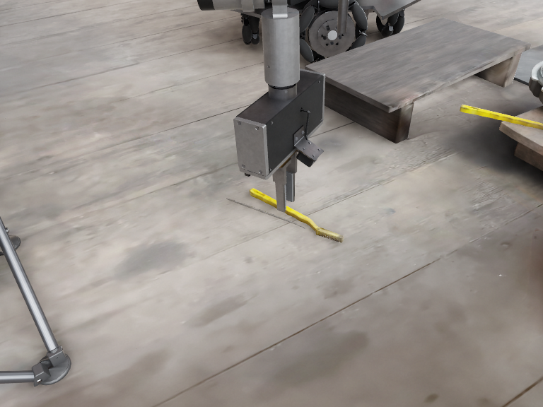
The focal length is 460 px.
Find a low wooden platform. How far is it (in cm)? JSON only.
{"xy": [398, 76], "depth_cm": 90.5}
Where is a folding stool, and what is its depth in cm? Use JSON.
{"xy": [56, 362], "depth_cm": 53.6}
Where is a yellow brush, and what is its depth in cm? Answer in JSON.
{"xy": [493, 116], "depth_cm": 77.1}
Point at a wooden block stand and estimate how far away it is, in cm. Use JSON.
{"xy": [532, 138], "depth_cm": 72.7}
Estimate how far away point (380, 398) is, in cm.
49.9
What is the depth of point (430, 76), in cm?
90.0
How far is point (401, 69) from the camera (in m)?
0.930
